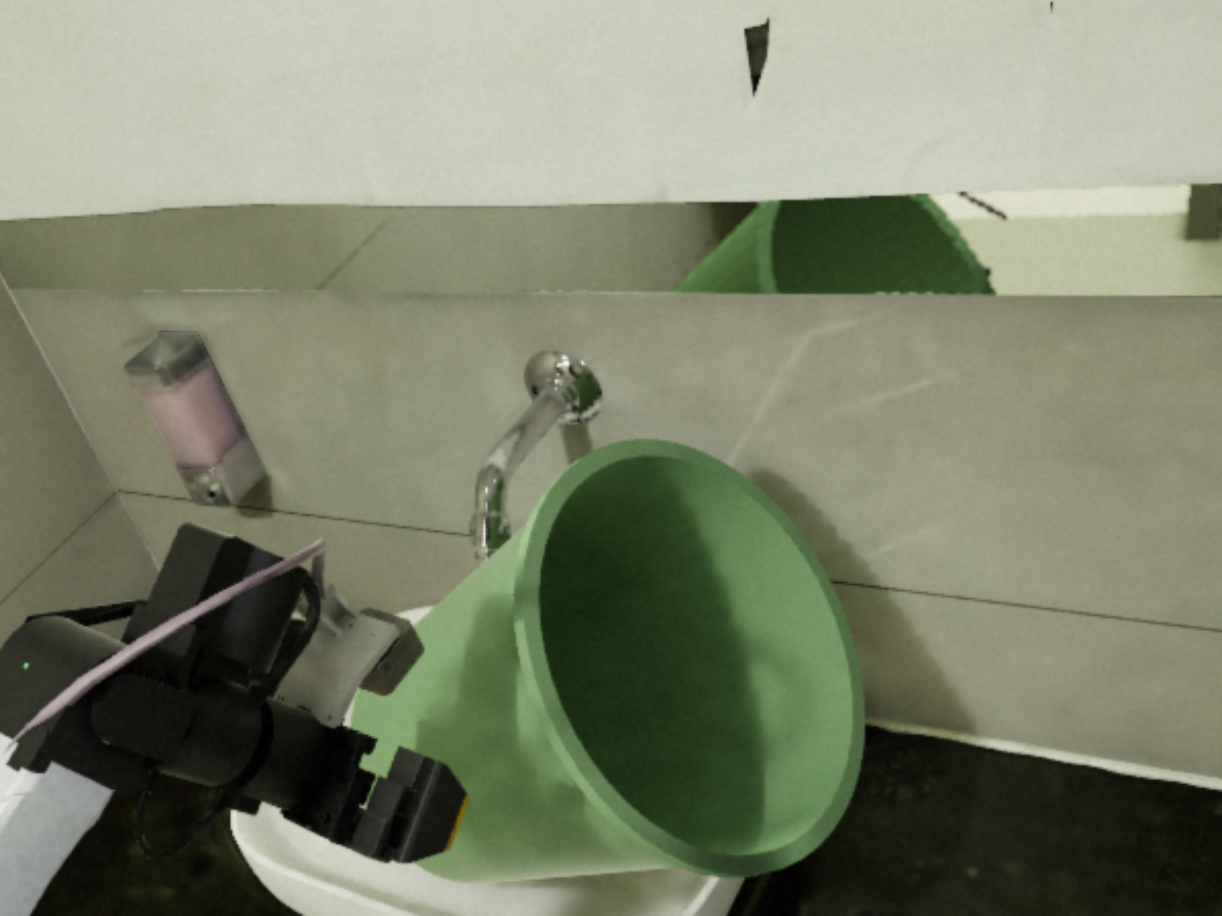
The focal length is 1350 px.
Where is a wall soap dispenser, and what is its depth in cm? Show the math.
Position in the image: (200, 431)
Edge pixels: (161, 435), (232, 399)
Size in pixels = sqrt((232 - 161)**2 + (435 - 399)**2) = 80 px
Actual size ~ 8.0 cm
Depth = focal length * actual size / size in pixels = 1350 * 8.0 / 80 = 135.0 cm
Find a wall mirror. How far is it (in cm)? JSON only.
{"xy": [196, 256], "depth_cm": 123.5}
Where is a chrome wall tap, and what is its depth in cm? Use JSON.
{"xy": [555, 376], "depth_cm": 110.1}
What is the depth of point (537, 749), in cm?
86.1
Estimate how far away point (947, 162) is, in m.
0.824
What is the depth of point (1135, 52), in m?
0.731
